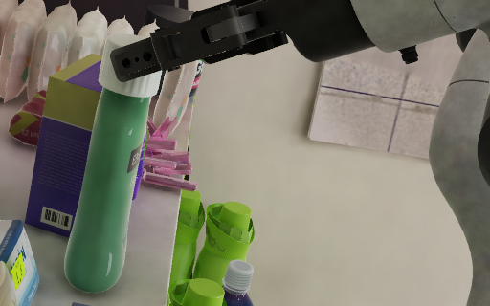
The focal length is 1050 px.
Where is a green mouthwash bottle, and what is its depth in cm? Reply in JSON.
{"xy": [121, 134], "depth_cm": 70.0}
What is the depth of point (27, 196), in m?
0.87
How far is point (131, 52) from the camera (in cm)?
66.2
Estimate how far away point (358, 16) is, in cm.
60.8
